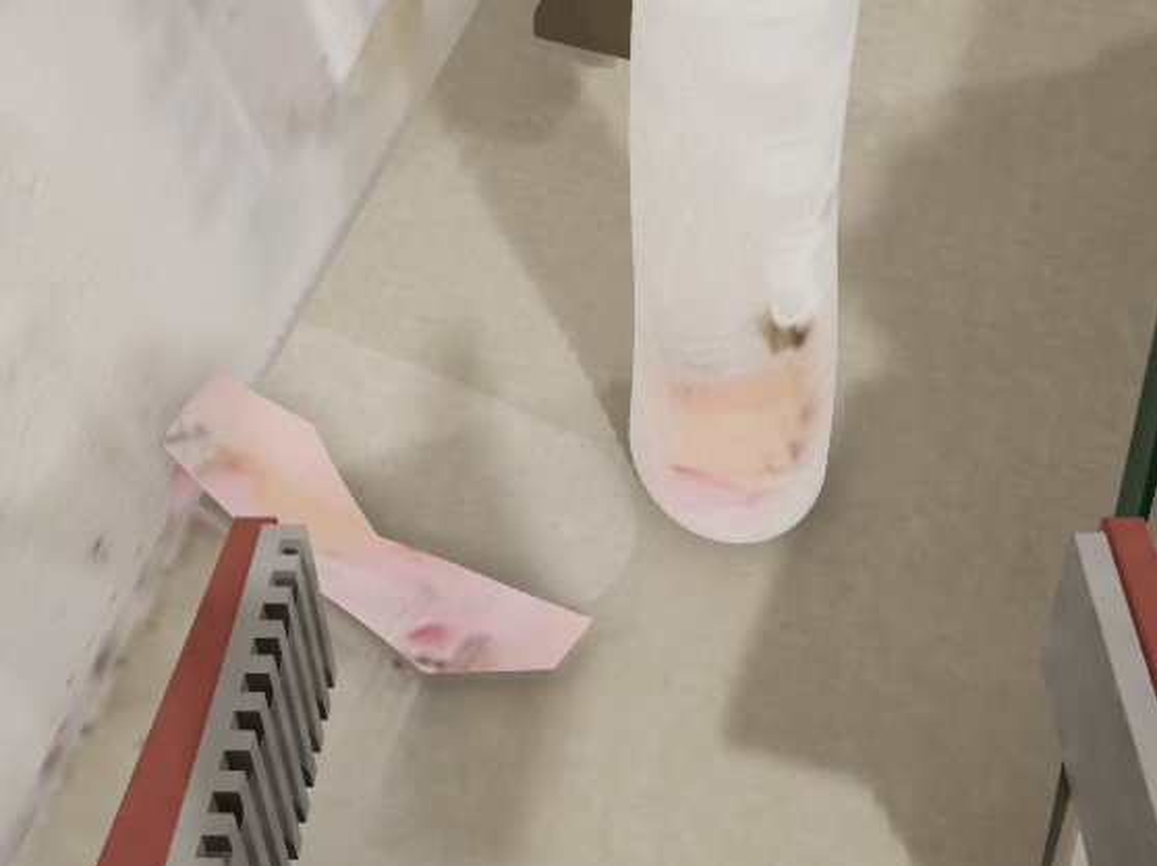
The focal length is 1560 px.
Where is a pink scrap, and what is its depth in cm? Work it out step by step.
Location: (264, 454)
Edge pixels: (178, 416), (541, 668)
Size in pixels = sqrt((541 - 178)^2 + (668 - 416)^2) = 442 px
Actual size ≈ 11.5 cm
Distance from the camera = focal length * actual size / size in pixels = 1560 * 11.5 / 442 = 40.6 cm
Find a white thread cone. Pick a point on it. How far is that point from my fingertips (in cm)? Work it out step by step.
Where the fingertips would meet: at (688, 595), depth ≈ 14.8 cm
White thread cone: at (737, 274), depth ≈ 30.8 cm
Forward = object depth - fingertip depth = 30.8 - 14.8 = 16.0 cm
Right of the fingertips ≈ 1.2 cm
Down from the fingertips ≈ -5.3 cm
Straight-line distance = sqrt(forward^2 + right^2 + down^2) = sqrt(16.0^2 + 1.2^2 + (-5.3)^2) = 16.9 cm
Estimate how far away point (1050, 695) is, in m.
0.15
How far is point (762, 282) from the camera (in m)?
0.31
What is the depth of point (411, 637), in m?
0.39
